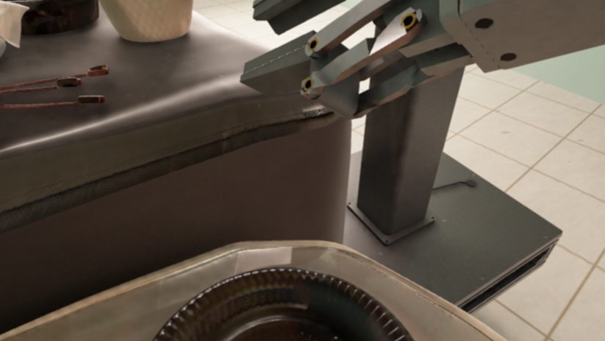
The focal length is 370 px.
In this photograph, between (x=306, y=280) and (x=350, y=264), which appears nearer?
(x=306, y=280)

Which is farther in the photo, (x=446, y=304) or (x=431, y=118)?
(x=431, y=118)

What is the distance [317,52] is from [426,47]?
0.049 meters

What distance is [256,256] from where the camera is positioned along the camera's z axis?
344 millimetres

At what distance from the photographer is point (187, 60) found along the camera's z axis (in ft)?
1.652

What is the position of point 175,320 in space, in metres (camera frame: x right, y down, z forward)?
(-0.084, 0.098, 0.246)

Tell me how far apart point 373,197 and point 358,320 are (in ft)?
2.185

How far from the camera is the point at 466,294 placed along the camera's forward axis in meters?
0.807

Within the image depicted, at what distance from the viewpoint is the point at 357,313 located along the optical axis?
269 millimetres

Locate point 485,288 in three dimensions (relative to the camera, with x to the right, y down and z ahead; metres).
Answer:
(0.428, 0.275, 0.850)

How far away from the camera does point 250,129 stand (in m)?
0.369

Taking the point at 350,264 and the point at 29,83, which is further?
the point at 29,83

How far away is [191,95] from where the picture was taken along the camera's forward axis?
389 millimetres

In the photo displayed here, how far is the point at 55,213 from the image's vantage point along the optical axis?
11.54 inches

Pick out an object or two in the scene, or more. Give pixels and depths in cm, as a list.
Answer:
- reddish-brown plant pot hanger [62,83]: 41.2 cm

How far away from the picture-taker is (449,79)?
70.5 cm

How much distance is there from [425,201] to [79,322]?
2.629 feet
